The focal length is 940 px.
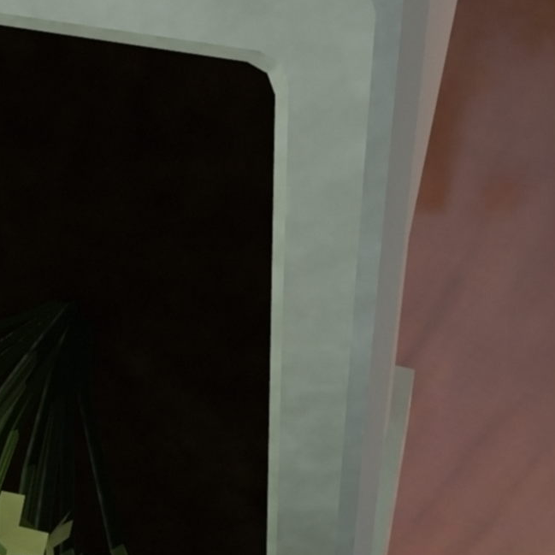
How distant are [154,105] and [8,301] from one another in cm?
3.7

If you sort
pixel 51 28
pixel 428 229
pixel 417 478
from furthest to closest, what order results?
pixel 417 478, pixel 428 229, pixel 51 28

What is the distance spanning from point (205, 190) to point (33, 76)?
2.2cm

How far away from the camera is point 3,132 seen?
10.7cm

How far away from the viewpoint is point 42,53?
100 millimetres

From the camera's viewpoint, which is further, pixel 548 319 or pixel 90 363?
pixel 548 319

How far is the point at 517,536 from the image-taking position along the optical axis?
31.7cm

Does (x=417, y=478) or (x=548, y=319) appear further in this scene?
(x=417, y=478)

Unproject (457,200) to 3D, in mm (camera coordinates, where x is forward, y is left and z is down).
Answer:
(253, -49, -21)

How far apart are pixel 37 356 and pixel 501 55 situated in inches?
6.40

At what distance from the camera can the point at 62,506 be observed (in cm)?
9.6

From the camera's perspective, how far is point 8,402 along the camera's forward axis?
3.54 inches

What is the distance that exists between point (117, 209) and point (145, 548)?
0.183ft

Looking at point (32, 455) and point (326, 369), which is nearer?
point (326, 369)

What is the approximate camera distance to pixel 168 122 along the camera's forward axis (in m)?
0.099

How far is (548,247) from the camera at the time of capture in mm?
254

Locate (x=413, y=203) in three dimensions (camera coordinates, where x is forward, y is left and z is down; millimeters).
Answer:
(100, -14, -8)

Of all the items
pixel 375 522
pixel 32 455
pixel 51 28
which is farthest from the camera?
pixel 375 522

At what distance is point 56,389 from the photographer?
0.350ft

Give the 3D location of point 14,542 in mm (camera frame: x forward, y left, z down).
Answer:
(74, 20, 21)

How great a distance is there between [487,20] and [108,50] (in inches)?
5.87

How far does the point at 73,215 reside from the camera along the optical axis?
11.0cm
